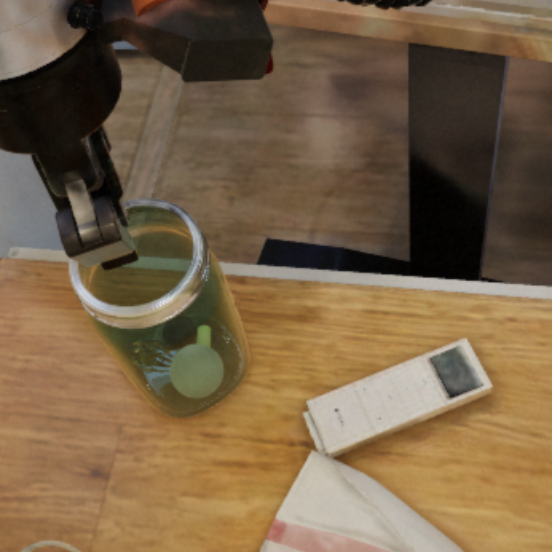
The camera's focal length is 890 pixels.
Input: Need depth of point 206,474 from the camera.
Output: 25.6in.
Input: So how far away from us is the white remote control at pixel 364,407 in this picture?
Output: Its depth is about 25.3in.
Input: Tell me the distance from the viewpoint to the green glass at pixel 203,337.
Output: Somewhere near 22.9in.
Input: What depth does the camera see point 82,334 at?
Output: Its depth is about 28.4in.
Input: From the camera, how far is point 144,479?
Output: Depth: 25.7in.
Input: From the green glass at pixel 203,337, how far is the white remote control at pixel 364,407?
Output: About 5.5in.
